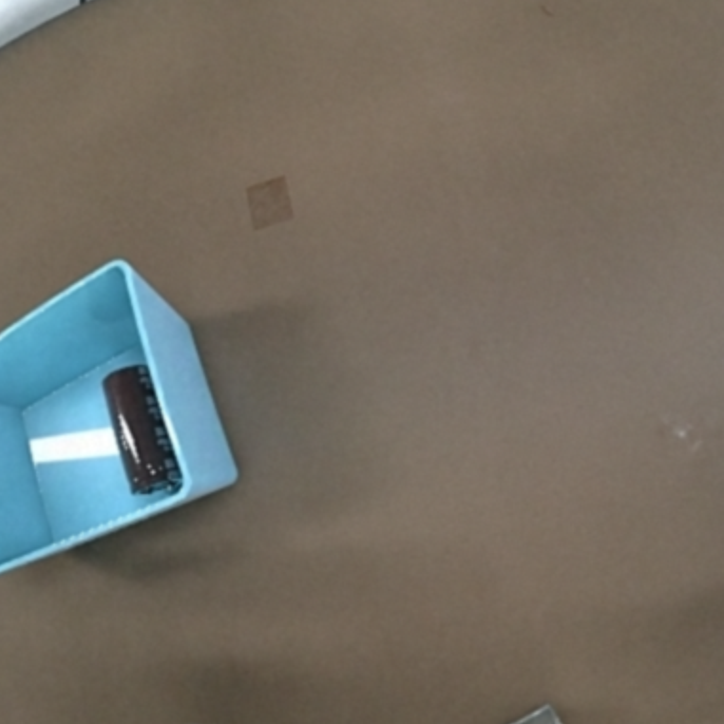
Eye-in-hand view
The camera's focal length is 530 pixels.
What is the Euclidean distance between point x=133, y=666 and the blue box at x=44, y=405?
[1] 0.298 m [2] 0.162 m

2

What is the Euclidean distance between point x=356, y=263 and point x=571, y=306?
[1] 0.110 m [2] 0.057 m [3] 0.029 m

1

What is the Euclidean distance between point x=483, y=299 and point x=723, y=61?
[1] 0.505 m [2] 0.262 m [3] 0.135 m [4] 0.070 m

2

What is the Euclidean distance between point x=57, y=21 and point x=694, y=371?
[1] 0.562 m [2] 2.005 m [3] 1.061 m [4] 0.297 m

1

What's the distance from my viewpoint to the blue box at x=44, y=405?
[1] 0.065 m [2] 0.134 m [3] 0.568 m [4] 0.276 m

4

Could you check if point x=356, y=263 is closer to the camera than 0.5 m?
[1] Yes [2] No

1

